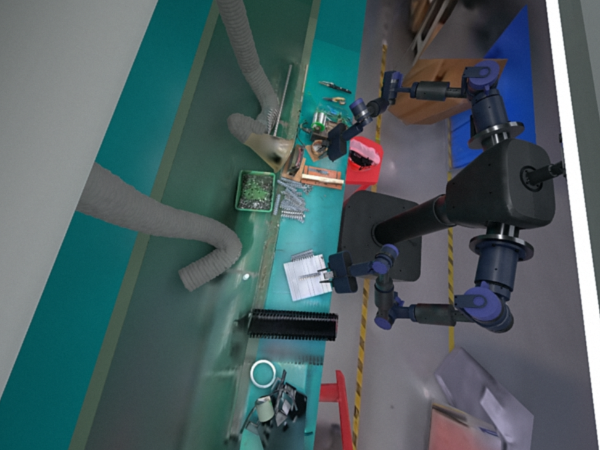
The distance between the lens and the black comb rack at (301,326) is 1108 mm.
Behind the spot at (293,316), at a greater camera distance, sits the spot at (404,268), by 574 mm.
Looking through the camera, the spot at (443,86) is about 1094 mm away.
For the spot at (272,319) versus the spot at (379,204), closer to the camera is the spot at (272,319).
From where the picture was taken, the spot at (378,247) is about 1677 mm away.
